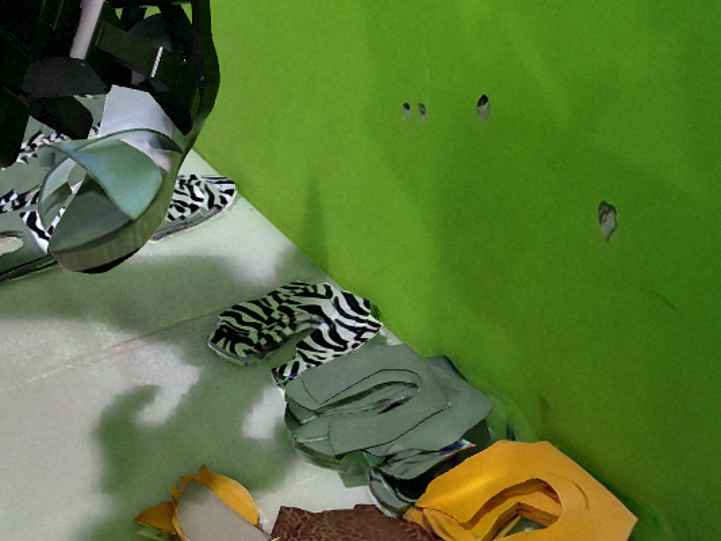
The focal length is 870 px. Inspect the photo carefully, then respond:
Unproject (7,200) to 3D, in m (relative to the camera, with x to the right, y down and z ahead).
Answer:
(-0.474, -0.094, 1.177)

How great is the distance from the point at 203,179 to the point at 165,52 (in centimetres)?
60.7

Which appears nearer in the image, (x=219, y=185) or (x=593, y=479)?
(x=593, y=479)

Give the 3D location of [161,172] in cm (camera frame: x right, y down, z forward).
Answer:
(-16.5, -8.1, 72.5)

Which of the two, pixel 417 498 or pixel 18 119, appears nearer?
pixel 18 119

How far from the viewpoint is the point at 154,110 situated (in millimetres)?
737

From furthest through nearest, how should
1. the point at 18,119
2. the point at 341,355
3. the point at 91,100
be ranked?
1. the point at 91,100
2. the point at 341,355
3. the point at 18,119

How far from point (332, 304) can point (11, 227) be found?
1.451 ft

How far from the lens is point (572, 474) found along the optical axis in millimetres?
740

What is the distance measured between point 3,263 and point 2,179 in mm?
218

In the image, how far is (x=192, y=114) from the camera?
694mm

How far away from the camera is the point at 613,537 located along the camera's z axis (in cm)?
68.3

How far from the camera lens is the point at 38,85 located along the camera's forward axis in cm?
65.4

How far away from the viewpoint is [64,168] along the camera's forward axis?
67.9 centimetres

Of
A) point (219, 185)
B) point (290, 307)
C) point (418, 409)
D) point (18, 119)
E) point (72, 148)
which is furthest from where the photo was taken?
point (219, 185)

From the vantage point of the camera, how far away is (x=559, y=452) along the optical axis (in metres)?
0.761

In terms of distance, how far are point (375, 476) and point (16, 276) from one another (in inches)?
20.56

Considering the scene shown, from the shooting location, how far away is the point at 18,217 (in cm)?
113.9

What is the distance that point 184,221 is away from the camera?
1.150 m

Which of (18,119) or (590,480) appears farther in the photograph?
(590,480)

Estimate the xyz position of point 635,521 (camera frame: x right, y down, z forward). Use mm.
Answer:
(218, 199, 693)

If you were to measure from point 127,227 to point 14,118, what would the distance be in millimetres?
133

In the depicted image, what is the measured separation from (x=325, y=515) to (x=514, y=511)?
0.162 metres
